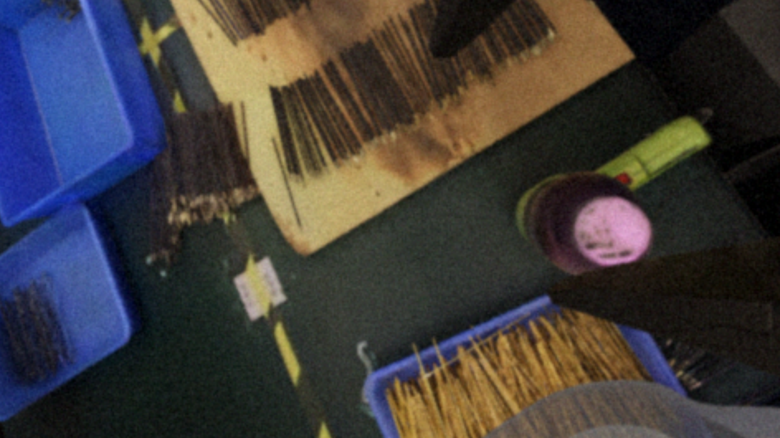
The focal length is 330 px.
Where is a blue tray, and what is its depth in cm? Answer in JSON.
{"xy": [96, 285], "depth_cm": 50.3}
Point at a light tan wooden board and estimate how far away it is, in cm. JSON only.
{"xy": [554, 83], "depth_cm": 35.6}
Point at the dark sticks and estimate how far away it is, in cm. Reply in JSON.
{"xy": [166, 194], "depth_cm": 46.7}
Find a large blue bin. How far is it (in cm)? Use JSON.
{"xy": [52, 121], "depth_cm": 54.5}
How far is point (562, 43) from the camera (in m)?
0.357
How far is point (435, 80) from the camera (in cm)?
38.5
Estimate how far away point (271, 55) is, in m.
0.440
